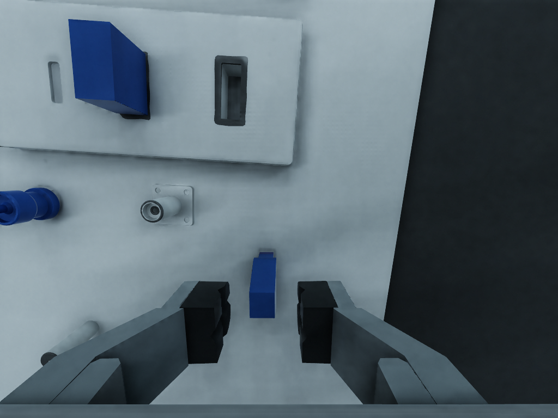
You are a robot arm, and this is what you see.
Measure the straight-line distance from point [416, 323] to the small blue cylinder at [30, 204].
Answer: 18.2 cm
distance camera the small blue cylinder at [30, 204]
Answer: 8.3 cm
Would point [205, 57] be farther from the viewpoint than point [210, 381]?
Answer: No
